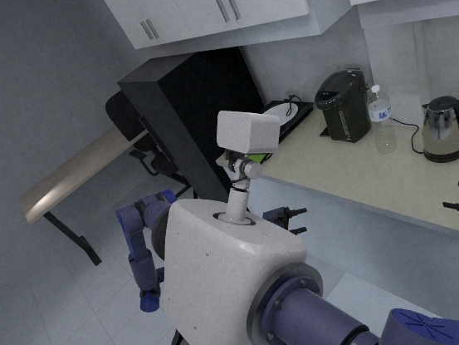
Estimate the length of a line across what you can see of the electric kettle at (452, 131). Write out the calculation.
True size ~ 22.8 cm
Edges: (452, 96), (452, 157)
Size in pixels = 157 - 96 = 61 px
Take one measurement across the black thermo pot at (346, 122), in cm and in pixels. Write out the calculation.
True size ~ 34.0 cm
Edges: (332, 73), (362, 137)
Size in pixels = sqrt((362 - 332)**2 + (137 - 73)**2) = 71 px
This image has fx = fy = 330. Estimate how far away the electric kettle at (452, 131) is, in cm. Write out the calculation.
Distance from the camera = focal length * true size / size in pixels = 330 * 22.8 / 61 = 123.3 cm
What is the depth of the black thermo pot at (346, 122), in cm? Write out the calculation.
Distance from the camera = focal length * true size / size in pixels = 330 * 34.0 / 71 = 158.0 cm
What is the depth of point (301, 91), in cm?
202.2
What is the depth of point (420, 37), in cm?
130.1
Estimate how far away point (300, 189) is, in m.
1.64
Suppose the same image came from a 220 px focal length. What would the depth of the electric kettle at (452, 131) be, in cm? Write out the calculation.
Distance from the camera = focal length * true size / size in pixels = 220 * 22.8 / 61 = 82.2 cm
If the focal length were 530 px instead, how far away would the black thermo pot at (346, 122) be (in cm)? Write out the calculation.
Distance from the camera = focal length * true size / size in pixels = 530 * 34.0 / 71 = 253.8 cm
